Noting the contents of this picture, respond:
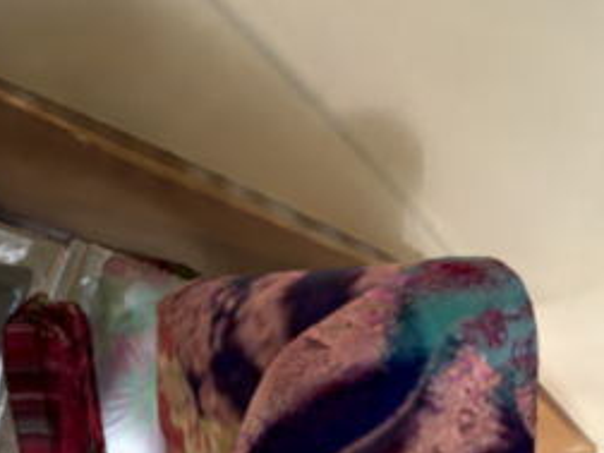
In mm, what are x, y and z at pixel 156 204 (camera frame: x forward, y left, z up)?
(247, 69, 11)

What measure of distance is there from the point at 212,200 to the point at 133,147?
4.0cm

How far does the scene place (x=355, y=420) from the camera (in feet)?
0.306

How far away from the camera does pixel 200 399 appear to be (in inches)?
6.23

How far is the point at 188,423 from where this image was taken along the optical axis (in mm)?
165

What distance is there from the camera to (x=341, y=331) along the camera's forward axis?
0.107 m

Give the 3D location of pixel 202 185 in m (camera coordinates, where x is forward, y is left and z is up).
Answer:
(0.210, 0.040, 0.017)

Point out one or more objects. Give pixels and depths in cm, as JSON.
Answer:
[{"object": "red plaid folded garment", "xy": [37, 372], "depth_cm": 26.6}]

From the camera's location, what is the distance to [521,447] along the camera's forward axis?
94mm

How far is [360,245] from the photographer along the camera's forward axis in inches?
11.12

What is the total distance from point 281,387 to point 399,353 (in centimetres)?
2.6

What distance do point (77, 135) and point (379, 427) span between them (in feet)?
0.474

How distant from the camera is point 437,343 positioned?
97 millimetres

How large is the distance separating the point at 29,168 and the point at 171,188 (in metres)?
0.080

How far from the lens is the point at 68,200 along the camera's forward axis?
278mm
